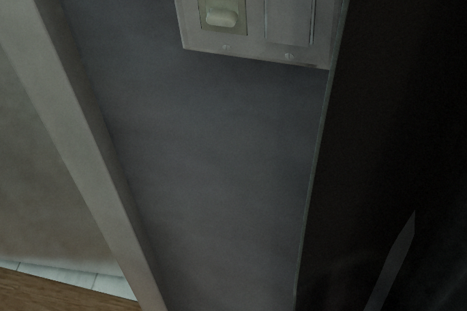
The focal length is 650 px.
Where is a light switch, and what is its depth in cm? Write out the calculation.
Location: (290, 29)
Edges: (267, 5), (312, 8)
Size in the image = sqrt((312 - 267)^2 + (8 - 5)^2) = 45 px
Physical size ≈ 2.9 cm
Distance from the camera = focal length * physical size / size in the image = 650 * 2.9 / 45 = 41.9 cm
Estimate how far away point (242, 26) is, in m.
0.447
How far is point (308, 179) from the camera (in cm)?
60.7
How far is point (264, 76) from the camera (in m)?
0.497
